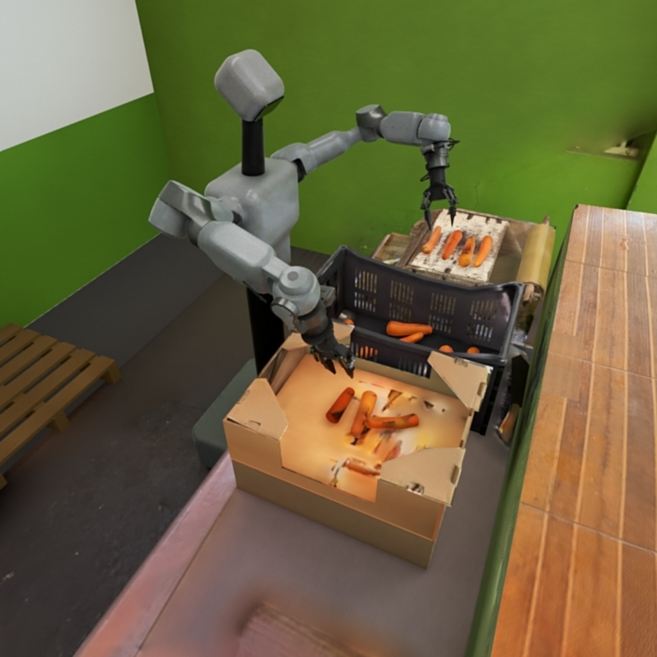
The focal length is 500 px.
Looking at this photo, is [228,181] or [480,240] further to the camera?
[480,240]

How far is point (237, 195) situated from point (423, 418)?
2.718 ft

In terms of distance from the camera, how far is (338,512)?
109.7 centimetres

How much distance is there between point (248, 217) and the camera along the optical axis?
150.5 centimetres

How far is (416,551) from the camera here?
41.57 inches

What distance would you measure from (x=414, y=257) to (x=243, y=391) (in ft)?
3.647

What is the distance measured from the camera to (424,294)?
1597mm

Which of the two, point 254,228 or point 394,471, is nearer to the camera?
point 394,471

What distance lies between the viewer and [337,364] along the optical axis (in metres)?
1.392

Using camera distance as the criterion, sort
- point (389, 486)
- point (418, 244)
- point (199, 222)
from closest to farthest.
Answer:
point (389, 486), point (199, 222), point (418, 244)

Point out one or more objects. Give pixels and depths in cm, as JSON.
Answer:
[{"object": "black plastic crate", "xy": [497, 348], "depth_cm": 159.6}, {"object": "orange carrot", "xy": [397, 328], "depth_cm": 163.2}, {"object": "cardboard box", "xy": [255, 485], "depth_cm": 118.6}]

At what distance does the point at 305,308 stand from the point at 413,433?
442mm

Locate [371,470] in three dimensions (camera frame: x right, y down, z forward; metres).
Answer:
(0.097, 0.318, 1.126)

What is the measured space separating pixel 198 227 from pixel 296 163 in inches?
30.70

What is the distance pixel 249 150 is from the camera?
4.887 ft

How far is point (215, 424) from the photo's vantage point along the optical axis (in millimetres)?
2229

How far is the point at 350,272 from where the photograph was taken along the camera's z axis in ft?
5.458

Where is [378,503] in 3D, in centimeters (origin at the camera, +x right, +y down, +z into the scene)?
(10.1, 34.9, 100.6)
